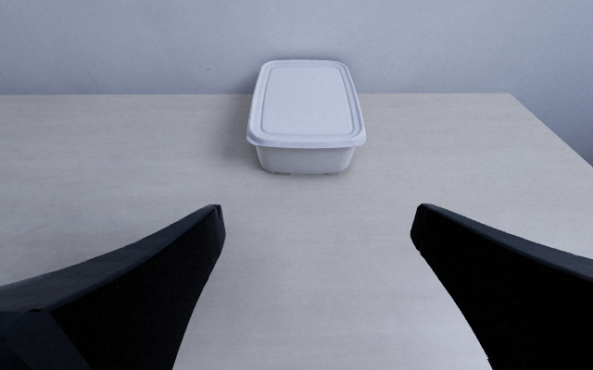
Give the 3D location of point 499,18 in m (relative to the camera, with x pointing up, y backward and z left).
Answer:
(0.236, -0.281, -0.289)

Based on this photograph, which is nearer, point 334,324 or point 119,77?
point 334,324

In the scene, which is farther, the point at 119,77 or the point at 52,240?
the point at 119,77

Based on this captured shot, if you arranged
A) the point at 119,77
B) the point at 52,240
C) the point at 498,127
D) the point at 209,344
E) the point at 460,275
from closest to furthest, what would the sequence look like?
the point at 460,275 < the point at 209,344 < the point at 52,240 < the point at 498,127 < the point at 119,77

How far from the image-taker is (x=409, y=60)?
0.324 metres

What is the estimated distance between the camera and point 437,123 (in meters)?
0.321

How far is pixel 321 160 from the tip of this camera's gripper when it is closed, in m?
0.142

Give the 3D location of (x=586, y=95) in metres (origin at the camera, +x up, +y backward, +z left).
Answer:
(0.172, -0.380, -0.557)

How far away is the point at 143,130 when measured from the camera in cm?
30.7

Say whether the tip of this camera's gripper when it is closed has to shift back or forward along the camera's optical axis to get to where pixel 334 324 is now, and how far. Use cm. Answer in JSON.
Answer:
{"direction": "forward", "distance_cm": 6.8}

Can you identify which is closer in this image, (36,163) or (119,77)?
(36,163)

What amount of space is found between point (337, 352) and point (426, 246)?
12.8cm

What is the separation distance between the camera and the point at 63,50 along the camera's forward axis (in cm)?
30.5

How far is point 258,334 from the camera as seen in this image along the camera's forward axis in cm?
16.4

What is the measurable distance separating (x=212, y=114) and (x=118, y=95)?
0.192m

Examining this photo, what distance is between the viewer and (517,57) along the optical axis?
0.323m

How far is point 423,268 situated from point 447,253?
141 millimetres

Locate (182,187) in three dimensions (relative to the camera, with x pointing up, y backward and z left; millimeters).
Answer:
(-3, -247, 142)

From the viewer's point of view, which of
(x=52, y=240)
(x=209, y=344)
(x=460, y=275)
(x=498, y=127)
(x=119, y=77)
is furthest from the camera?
(x=119, y=77)

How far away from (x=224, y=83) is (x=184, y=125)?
0.345 ft

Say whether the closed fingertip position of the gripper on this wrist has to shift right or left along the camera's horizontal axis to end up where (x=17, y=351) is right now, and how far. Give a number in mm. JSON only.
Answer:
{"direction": "left", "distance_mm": 51}

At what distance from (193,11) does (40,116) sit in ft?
1.026

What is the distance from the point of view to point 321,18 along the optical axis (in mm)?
278

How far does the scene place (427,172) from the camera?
0.863ft

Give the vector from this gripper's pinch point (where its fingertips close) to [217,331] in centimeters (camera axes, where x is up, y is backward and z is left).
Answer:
(-10.5, -6.4, 7.7)

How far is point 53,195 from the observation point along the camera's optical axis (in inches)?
9.43

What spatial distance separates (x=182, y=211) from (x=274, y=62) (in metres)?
0.254
